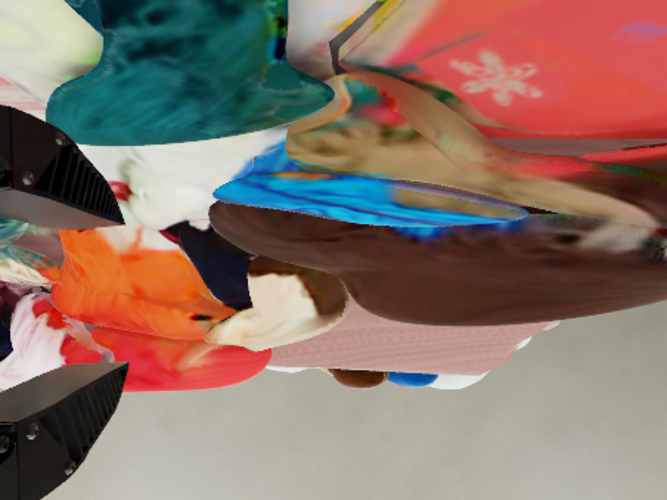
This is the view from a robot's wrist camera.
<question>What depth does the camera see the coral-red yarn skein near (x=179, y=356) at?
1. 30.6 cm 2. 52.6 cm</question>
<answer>2</answer>
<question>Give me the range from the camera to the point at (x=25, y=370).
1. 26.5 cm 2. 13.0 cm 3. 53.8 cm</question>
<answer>3</answer>
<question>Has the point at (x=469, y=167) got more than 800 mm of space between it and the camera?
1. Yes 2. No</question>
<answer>2</answer>
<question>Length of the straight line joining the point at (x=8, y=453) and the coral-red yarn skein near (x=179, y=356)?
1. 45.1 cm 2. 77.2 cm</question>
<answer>1</answer>
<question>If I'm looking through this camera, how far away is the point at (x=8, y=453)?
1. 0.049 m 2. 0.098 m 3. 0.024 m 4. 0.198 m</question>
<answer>2</answer>
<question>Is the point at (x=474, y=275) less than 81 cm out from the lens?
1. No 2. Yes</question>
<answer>2</answer>
